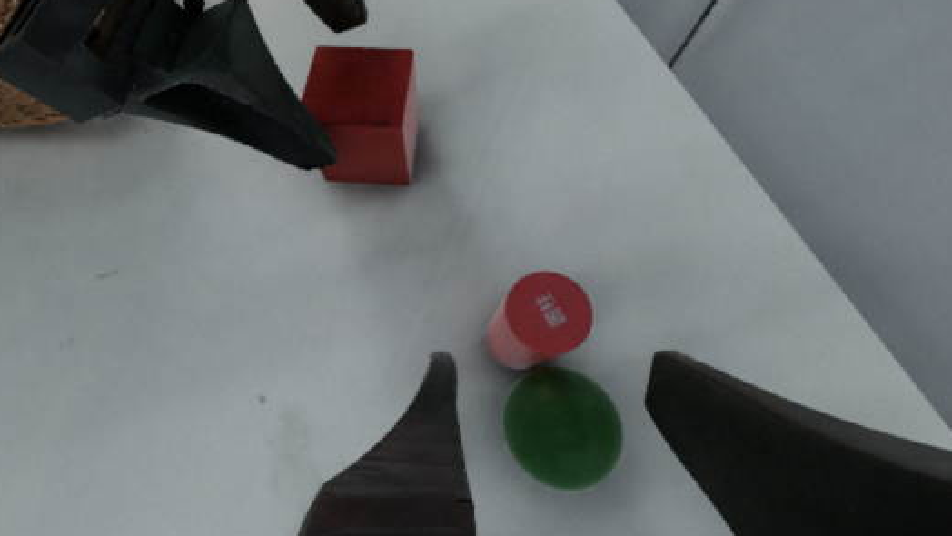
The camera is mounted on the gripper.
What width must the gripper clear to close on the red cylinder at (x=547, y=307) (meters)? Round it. 0.03 meters
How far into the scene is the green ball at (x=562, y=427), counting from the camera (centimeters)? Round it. 13 centimeters
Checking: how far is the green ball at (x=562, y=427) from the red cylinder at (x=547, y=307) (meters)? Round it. 0.04 meters
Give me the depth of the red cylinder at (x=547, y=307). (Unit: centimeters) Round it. 13 centimeters
